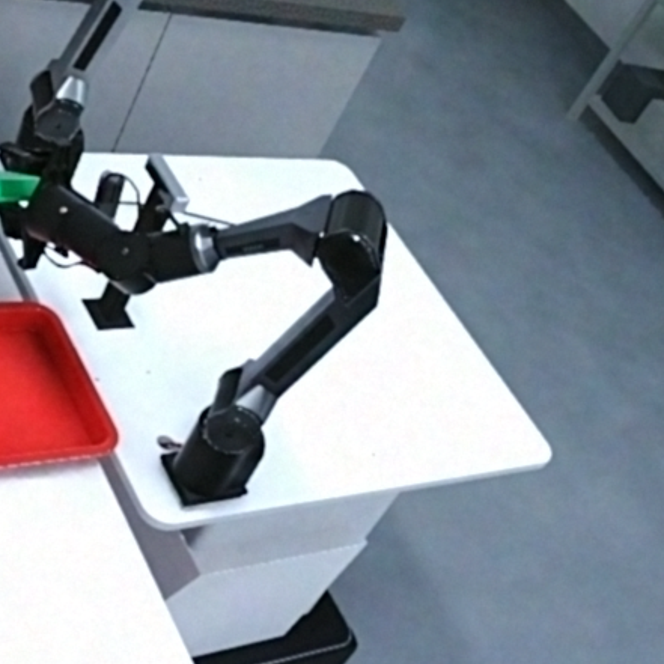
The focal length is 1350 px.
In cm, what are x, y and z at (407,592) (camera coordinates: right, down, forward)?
(15.4, 53.6, 277.3)

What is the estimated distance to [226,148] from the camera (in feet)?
9.015

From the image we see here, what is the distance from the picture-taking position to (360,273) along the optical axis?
1395 millimetres

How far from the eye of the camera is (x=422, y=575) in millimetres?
2828

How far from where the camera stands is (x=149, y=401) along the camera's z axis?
173.2 centimetres

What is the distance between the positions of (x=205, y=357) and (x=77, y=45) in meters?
0.455

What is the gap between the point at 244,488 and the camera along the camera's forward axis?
5.481ft

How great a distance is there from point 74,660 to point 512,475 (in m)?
1.942

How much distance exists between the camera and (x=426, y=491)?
3027mm

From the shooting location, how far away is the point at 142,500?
5.262 feet

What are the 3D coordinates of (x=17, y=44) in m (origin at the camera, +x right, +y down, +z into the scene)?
(-0.542, -0.495, 2.299)

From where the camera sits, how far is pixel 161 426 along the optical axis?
67.26 inches

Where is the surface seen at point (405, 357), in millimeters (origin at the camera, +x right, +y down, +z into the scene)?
(111, 39, 2052)

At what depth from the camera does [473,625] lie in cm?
279.2
